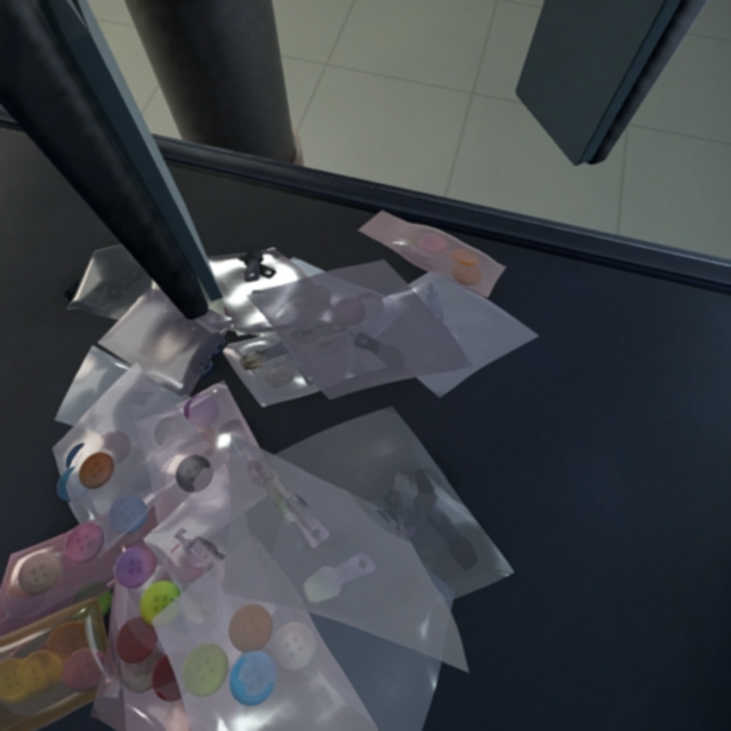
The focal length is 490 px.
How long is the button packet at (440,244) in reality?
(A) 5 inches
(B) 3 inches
(B)
